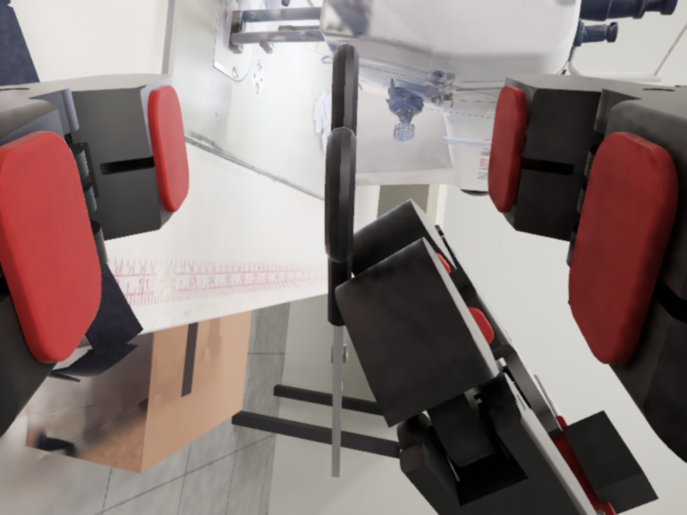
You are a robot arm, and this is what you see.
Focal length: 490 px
Out of the spot at (223, 13) and the spot at (9, 370), which is closer in?
=> spot at (9, 370)
What's the spatial distance between the spot at (223, 13) and the spot at (152, 258)? Use cm. A rough figure will do.
=> 17
How far away does the spot at (408, 253) sit from the point where this was shot? Use cm. A rough figure will do.
=> 17
how far is it the spot at (93, 353) to the spot at (318, 191)
Use cm. A rough figure will do.
=> 38
Give me the depth of the spot at (451, 503). Use cm. A rough figure will do.
=> 16
From this vantage point, how far off is the spot at (93, 353)? Use cm. A rough figure will do.
=> 23
